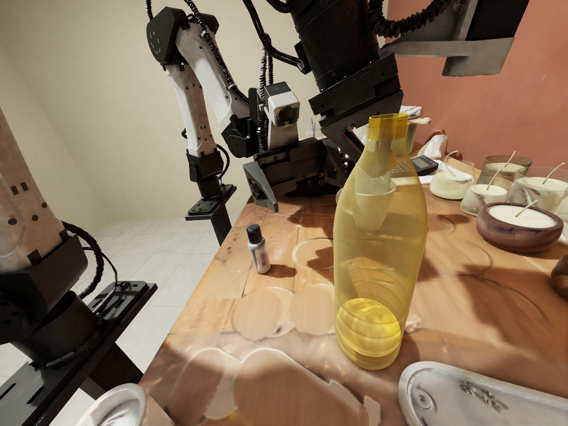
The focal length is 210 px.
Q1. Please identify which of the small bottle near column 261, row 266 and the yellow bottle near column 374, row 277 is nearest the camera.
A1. yellow bottle

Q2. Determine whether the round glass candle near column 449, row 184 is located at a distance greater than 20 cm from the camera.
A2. yes

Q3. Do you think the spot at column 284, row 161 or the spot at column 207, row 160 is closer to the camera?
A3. spot at column 284, row 161

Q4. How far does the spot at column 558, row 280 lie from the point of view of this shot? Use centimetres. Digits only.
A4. 25.0

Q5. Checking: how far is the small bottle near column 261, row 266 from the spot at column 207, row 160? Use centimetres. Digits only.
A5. 34.9

